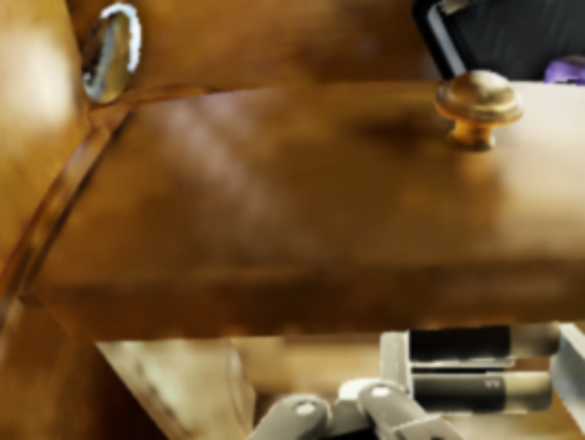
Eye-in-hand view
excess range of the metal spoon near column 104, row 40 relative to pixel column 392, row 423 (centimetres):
21
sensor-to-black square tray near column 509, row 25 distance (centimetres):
27
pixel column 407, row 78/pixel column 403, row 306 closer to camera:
pixel column 403, row 306
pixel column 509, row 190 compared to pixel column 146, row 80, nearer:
pixel column 509, row 190
